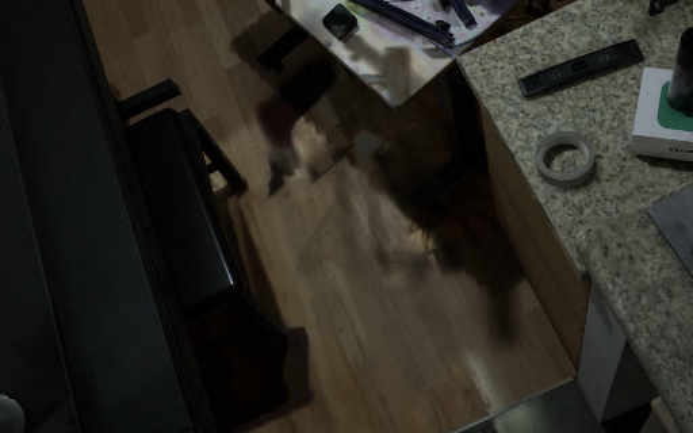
> Looking at this photo, what's the depth of the small black cube at pixel <341, 25>?
1.82m.
> depth check: the black spirit level at pixel <546, 79> beyond the spot at <432, 152>?
No.
> What depth does the camera see the tape roll at pixel <555, 137> at?
1.47m.
> So how far away from us is the spot at <538, 95> in this picture?
1.55m.
